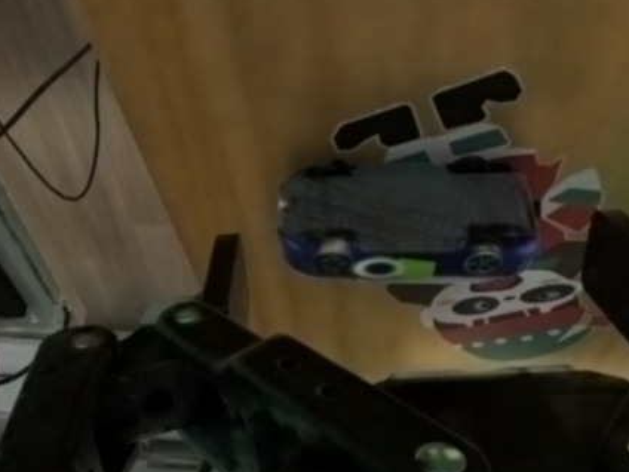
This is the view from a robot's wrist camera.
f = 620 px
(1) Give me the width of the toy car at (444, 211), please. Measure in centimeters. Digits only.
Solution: 3.3
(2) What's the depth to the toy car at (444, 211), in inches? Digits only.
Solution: 6.4
